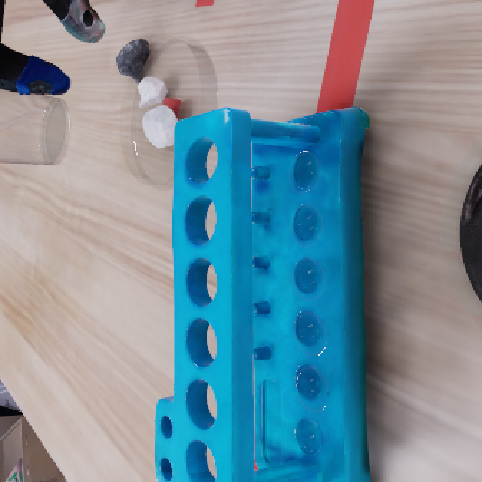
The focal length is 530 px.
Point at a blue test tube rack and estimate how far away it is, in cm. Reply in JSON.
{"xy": [301, 261], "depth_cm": 23.5}
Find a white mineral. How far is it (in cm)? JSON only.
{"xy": [159, 134], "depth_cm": 33.2}
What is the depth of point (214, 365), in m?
0.188
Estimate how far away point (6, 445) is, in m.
1.939
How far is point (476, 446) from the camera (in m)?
0.188
